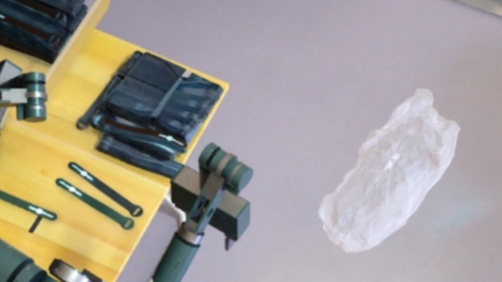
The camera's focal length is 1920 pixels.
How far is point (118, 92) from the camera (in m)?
4.14
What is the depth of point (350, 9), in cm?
494.2
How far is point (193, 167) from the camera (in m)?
4.71
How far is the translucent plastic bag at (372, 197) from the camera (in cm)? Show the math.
Physical span: about 41.4 cm
Edge pixels: (337, 244), (437, 113)
Span in pixels = sqrt((437 - 337)^2 + (244 - 113)^2) = 165 px
Distance = focal length * physical span / span in pixels = 1920 * 41.4 / 165 = 481.7 cm
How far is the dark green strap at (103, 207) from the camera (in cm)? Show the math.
Physical span: about 20.2 cm
Edge pixels: (57, 177), (133, 227)
Span in pixels = sqrt((133 - 57)^2 + (227 - 177)^2) = 91 px
Distance = focal length * physical span / span in pixels = 1920 * 20.2 / 91 = 426.2 cm
